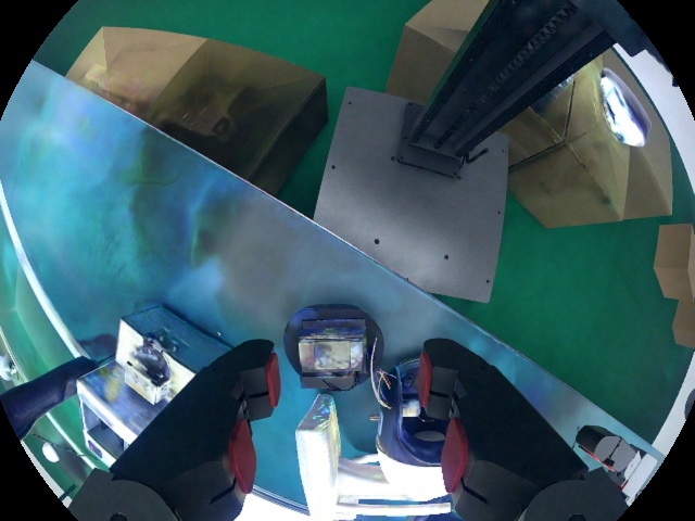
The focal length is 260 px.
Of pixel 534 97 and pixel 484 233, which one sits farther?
pixel 484 233

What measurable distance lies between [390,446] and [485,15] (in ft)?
1.593

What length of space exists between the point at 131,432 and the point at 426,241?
66.2 centimetres

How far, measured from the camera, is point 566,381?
111.3 centimetres

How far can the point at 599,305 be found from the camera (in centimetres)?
110.7

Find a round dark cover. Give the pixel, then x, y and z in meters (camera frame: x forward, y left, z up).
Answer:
[315, 333], at (0.221, 0.028, -0.065)

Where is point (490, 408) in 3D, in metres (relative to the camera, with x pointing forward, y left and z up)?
(0.086, -0.061, -0.063)

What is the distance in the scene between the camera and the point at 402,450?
18.6cm

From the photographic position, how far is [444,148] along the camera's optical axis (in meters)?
0.568

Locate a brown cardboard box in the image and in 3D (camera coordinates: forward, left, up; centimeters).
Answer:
(580, 174), at (60.6, -81.6, 30.2)

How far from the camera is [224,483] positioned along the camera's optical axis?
0.061 meters

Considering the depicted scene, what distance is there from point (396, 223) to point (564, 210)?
0.862 metres

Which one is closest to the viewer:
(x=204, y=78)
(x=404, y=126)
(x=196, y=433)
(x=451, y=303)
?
(x=196, y=433)

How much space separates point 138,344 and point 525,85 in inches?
24.64

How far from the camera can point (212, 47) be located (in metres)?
0.669

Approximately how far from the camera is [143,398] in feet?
0.601

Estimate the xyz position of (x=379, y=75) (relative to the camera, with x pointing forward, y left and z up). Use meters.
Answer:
(1.017, -0.154, 0.893)

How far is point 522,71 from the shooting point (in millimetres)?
253

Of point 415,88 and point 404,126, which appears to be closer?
point 404,126
